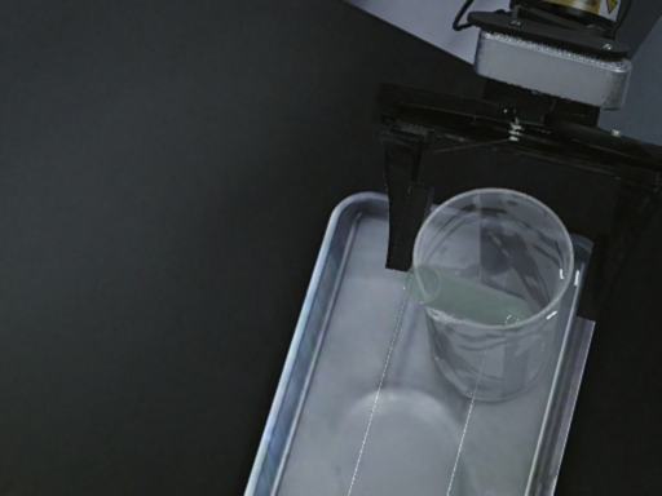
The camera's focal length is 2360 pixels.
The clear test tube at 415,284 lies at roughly 1.09 m from the camera.
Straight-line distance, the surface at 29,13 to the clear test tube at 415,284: 0.37 m.
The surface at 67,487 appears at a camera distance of 1.21 m.
